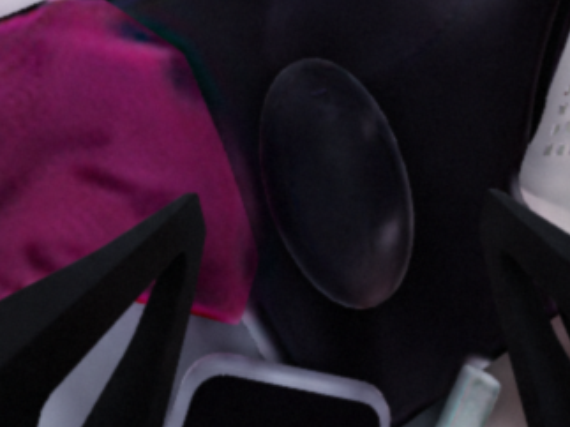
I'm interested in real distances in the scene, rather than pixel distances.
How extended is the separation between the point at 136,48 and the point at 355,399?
156 mm

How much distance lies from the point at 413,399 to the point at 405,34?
169mm

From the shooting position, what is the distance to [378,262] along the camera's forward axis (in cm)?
17.3

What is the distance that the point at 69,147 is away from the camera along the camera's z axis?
177 millimetres

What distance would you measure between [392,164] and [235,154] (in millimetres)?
67

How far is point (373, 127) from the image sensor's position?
6.61 inches

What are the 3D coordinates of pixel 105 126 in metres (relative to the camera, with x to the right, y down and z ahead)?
(-0.067, -0.037, 0.176)

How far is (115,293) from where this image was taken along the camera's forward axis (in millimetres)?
83

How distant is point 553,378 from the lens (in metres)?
0.092

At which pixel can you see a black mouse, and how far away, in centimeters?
(367, 230), 16.9 centimeters

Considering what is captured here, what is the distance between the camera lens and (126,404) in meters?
0.102

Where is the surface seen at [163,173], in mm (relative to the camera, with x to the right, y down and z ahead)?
(-46, -19, 183)

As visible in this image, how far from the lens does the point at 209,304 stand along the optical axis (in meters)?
0.198

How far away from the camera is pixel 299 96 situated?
0.546ft

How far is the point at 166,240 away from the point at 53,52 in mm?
117

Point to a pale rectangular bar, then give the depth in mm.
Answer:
[472,382], 212 mm
